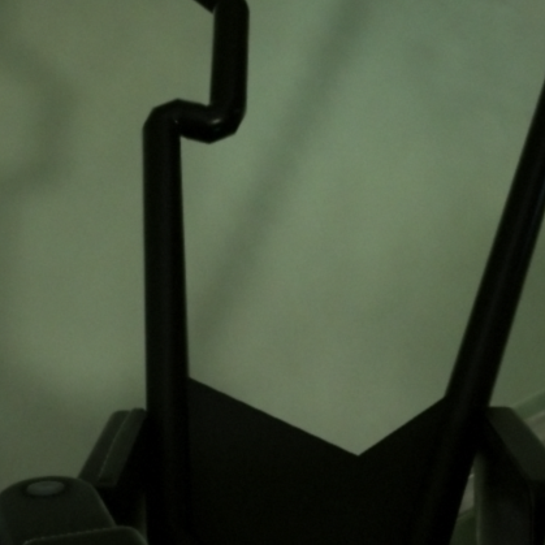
**Question:** Could you estimate how much farther point (26,12) is from the camera than point (451,412)?
**Answer:** ~0.156 m

**Question:** For this photo, is point (81,151) or the black clothes hanger at (255,518) closer to the camera?
**Answer:** the black clothes hanger at (255,518)

**Question:** Work out how far point (64,86) is from the black clothes hanger at (255,518).
**Answer:** ~0.185 m

**Question:** Estimate depth: point (64,86).
**Answer:** ~0.294 m

**Question:** Depth to point (38,506), please.
**Answer:** ~0.108 m

**Question:** Depth reading at point (337,345)?
**Answer:** ~0.252 m

